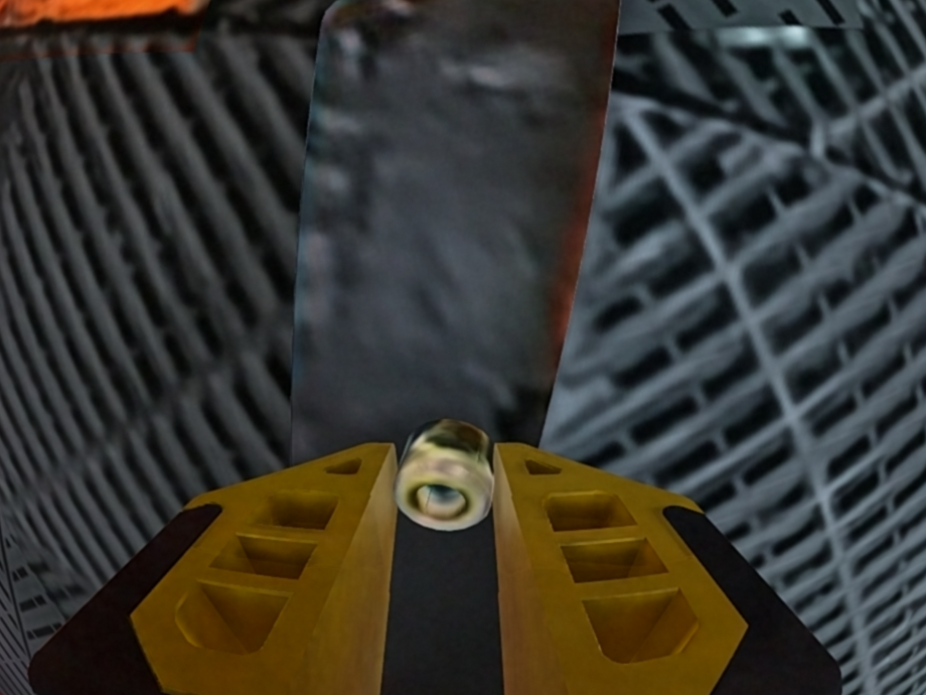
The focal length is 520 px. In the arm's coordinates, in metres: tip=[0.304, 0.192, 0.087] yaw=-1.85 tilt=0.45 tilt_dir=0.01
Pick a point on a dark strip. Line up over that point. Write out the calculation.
Dark strip: at (422, 132)
Where the gripper would land: (458, 431)
Offset right in the picture ≈ -0.007 m
Offset up in the picture ≈ 0.066 m
Picture right, in the arm's axes = (cos(yaw), sin(yaw)) = (cos(-1.85), sin(-1.85)) = (-0.276, -0.961)
Picture up, in the arm's axes = (-sin(yaw), cos(yaw)) = (0.961, -0.276)
Move = offset right * picture right + offset up * picture up = -0.007 * (-0.276, -0.961) + 0.066 * (0.961, -0.276) = (0.065, -0.011) m
New position = tip + move = (0.304, 0.192) + (0.065, -0.011) = (0.369, 0.181) m
Length of the move = sqrt(0.065^2 + (-0.011)^2) = 0.066 m
Lined up already (within 0.02 m)? 0.066 >= 0.02, so no
